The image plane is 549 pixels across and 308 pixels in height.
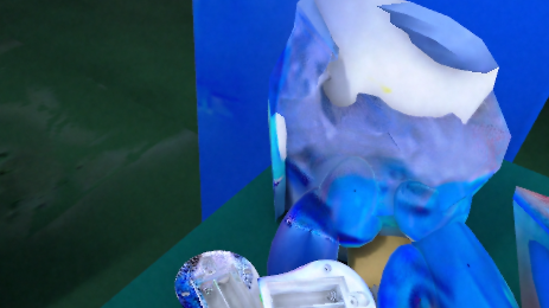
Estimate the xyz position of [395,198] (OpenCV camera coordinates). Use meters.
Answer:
(0.092, 0.034, 0.358)

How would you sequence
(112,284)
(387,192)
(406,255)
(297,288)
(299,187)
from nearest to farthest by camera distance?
(297,288)
(406,255)
(387,192)
(299,187)
(112,284)

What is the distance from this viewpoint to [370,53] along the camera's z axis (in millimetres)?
374

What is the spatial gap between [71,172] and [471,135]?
4.766 feet

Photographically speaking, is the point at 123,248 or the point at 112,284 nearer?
the point at 112,284

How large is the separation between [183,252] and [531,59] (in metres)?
0.425

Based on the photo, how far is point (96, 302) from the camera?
46.43 inches

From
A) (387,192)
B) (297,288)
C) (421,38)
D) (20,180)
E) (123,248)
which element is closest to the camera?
(297,288)

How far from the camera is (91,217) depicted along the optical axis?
1.409m

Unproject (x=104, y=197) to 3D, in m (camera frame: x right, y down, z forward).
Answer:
(-0.548, 0.140, 1.483)

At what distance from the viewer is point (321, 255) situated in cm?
33.0

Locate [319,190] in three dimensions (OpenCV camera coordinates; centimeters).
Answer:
(3.6, 2.9, 37.3)

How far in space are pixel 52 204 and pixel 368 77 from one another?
52.15 inches

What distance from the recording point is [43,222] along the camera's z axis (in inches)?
54.16

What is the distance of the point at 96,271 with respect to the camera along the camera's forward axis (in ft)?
4.114

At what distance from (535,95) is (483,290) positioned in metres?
0.330

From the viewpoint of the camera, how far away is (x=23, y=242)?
130.9 cm

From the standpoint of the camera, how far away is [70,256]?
128.6cm

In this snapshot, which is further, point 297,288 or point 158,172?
point 158,172

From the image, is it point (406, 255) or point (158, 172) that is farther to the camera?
point (158, 172)

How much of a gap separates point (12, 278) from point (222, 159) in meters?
0.731

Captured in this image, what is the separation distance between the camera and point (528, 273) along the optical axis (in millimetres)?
343

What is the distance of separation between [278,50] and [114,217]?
0.930m
